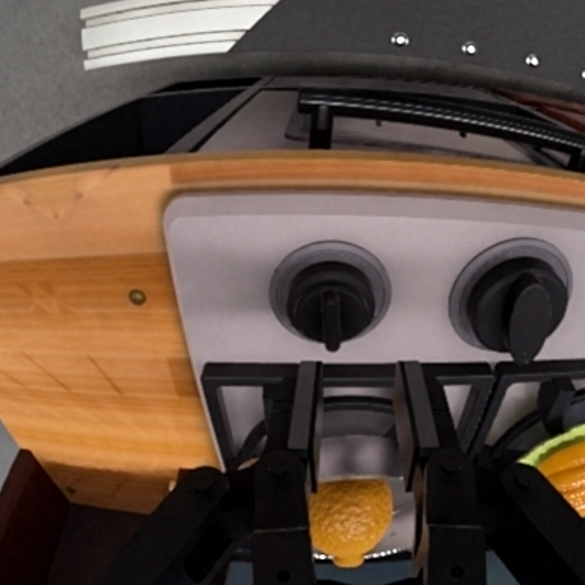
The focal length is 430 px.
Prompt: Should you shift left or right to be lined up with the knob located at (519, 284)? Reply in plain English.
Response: In the photo, the knob located at (519, 284) is found to the right of the gripper.

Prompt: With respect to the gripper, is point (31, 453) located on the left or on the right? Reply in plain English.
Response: For alignment with point (31, 453), the direction of travel is left.

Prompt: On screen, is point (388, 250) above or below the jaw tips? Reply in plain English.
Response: In the picture, point (388, 250) is above the jaw tips.

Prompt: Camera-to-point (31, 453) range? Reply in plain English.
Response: Seen from the camera, point (31, 453) lies at a depth of 277 millimetres.

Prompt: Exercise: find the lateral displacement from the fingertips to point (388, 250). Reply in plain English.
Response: The lateral shift required before the jaws line up with point (388, 250) is 13 millimetres to the right.

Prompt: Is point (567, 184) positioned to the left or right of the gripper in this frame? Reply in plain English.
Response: To grasp point (567, 184), the jaws have to slide right.

